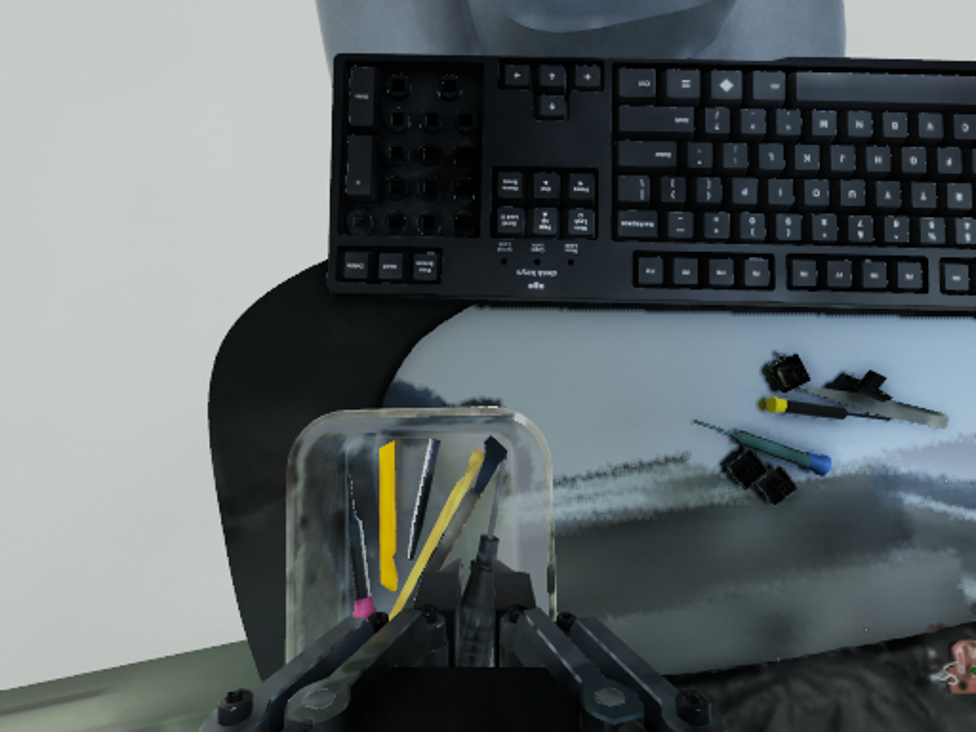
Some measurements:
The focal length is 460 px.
How far is the pink capped mini screwdriver @ (361, 580) from where the picture was taken? No need to be exact. Answer: Roughly 23 cm.
Side of the black keyboard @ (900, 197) with respect to the end effector: left or right? Answer: Right.
how much to nudge the hand left or right for the blue capped mini screwdriver @ (793, 454)
No need to be exact. Answer: Right by 17 cm.
how do i move the hand so it points straight at the pink capped mini screwdriver @ (361, 580), left/right and up/down
No need to be exact. Answer: Left by 6 cm, down by 2 cm.
Compute the lateral displacement of the clear plastic tub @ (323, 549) from the center of the fingertips. No need to be exact. Answer: Left by 8 cm.
Check which is nearer my gripper tips — the spot at (569, 149) or the yellow grey utility knife. Answer: The yellow grey utility knife.
Distance from the jaw tips to the blue capped mini screwdriver @ (793, 454) along the approach axis? No need to be exact. Answer: Roughly 5 cm.
